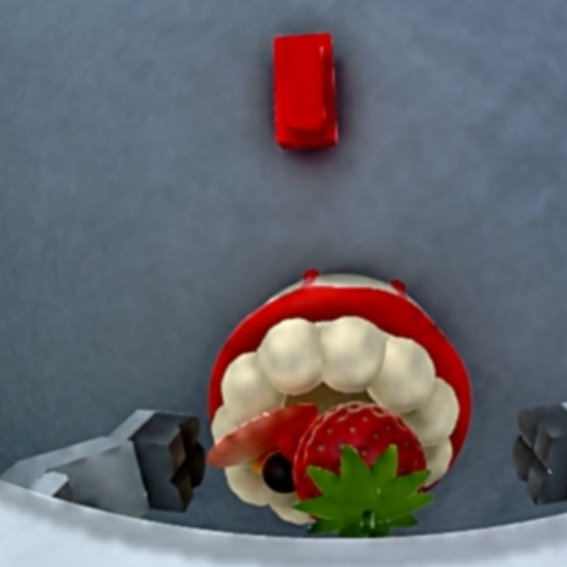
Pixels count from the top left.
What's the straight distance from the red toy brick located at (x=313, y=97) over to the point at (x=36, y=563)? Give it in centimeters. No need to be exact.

11 cm

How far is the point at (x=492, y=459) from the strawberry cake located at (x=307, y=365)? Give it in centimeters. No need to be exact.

9 cm

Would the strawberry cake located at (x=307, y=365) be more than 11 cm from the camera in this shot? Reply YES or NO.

NO

